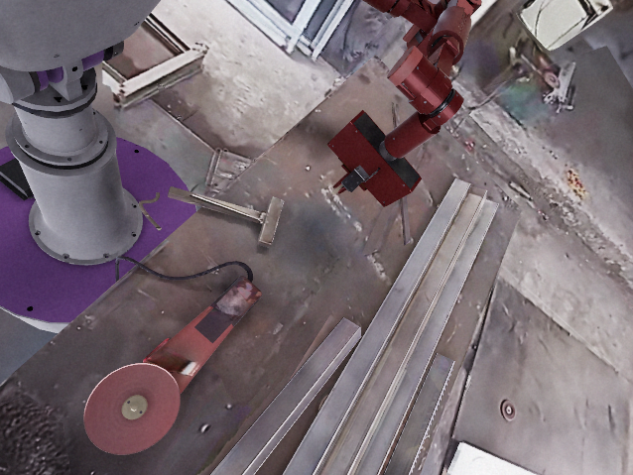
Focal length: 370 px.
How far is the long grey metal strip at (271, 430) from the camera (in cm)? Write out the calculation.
True size ≈ 5.2 cm
Endpoints: (257, 418), (281, 439)
Size in the image = √((281 − 257)² + (439 − 418)²) = 32 px
Depth = focal length × true size ÷ size in the image = 370 × 5.2 ÷ 32 = 60.1 cm
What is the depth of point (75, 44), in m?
0.38
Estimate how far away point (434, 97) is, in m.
0.50
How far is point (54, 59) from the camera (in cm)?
38.5
